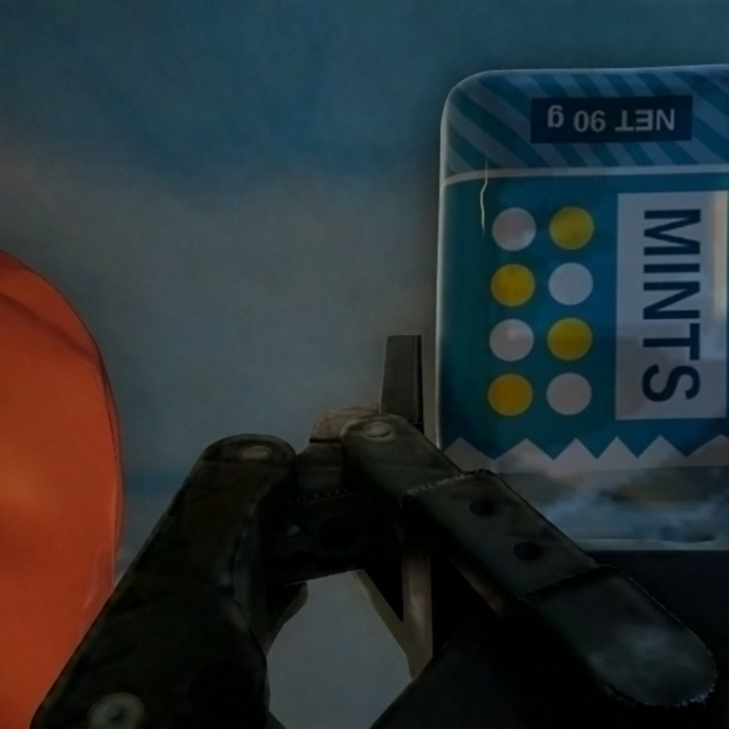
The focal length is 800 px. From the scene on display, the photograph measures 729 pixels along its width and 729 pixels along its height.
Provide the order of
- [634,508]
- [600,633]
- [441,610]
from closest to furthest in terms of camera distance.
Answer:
[600,633], [441,610], [634,508]

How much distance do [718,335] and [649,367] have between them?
13 millimetres

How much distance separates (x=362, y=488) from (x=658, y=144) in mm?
82

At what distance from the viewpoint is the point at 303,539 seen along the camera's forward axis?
119 mm

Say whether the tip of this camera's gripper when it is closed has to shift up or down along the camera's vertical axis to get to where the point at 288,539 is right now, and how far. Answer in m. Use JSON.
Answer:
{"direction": "down", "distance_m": 0.026}

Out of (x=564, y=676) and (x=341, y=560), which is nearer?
(x=564, y=676)

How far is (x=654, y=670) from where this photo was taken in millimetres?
70

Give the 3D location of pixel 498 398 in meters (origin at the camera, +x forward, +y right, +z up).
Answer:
(0.147, 0.025, -0.006)

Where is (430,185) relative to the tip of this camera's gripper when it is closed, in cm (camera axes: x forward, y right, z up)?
(1.5, -2.9, 4.1)

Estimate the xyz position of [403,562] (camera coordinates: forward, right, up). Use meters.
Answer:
(0.107, 0.005, -0.026)

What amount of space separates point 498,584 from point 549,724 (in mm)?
14

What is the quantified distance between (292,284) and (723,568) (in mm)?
119

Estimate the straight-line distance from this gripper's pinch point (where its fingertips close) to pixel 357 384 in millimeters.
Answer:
49

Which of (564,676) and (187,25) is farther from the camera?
(187,25)

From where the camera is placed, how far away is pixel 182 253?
19.0cm

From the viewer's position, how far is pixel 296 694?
7.58 inches

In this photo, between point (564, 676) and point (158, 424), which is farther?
point (158, 424)

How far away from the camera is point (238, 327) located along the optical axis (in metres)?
0.19

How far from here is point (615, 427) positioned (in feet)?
0.48

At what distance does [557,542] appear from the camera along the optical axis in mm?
89

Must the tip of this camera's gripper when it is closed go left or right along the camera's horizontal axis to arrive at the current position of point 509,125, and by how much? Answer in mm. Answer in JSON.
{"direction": "left", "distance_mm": 18}

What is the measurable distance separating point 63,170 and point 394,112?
80mm

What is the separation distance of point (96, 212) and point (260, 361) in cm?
5.3

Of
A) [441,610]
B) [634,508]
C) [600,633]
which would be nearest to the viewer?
[600,633]

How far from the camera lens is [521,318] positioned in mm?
146

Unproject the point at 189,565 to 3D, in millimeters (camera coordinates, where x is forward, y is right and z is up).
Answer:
(95, -21, -24)

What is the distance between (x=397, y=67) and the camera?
0.606ft
